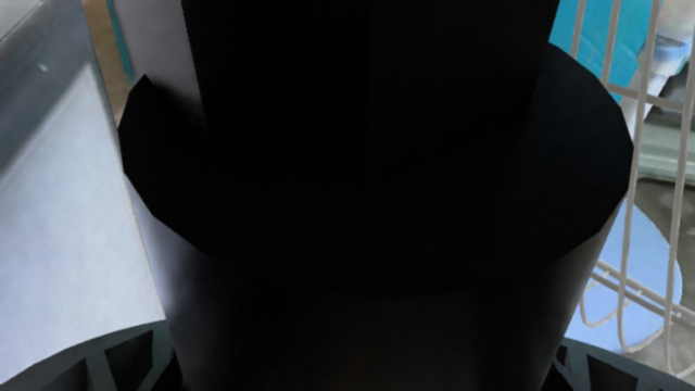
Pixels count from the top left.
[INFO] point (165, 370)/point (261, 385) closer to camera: point (261, 385)
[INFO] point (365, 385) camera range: 0.040 meters
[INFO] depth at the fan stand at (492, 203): 0.040 meters
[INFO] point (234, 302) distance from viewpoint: 0.038 meters
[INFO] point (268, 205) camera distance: 0.039 meters
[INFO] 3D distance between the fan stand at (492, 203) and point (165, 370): 0.055 meters
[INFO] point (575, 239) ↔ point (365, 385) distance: 0.017 meters
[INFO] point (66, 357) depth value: 0.079 meters
